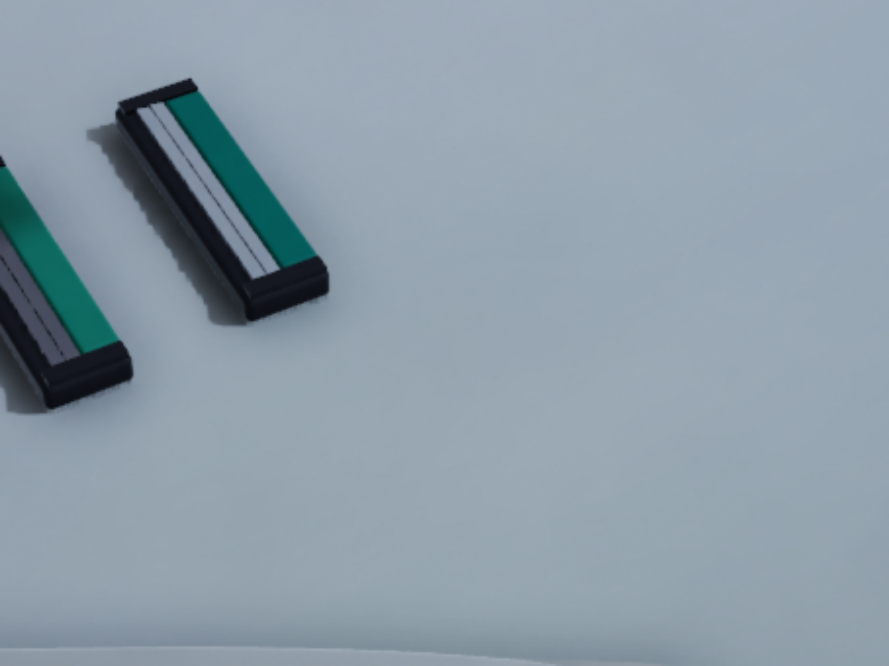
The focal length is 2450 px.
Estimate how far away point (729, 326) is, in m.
0.29
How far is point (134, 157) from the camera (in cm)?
30.5
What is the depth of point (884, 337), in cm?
29.0
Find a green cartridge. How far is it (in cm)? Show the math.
Location: (190, 177)
Endpoints: (182, 225), (258, 173)
Apparent size = √((258 − 182)² + (225 − 173)²) = 92 px
True size ≈ 1.1 cm
Depth = focal length × true size ÷ apparent size = 2450 × 1.1 ÷ 92 = 29.3 cm
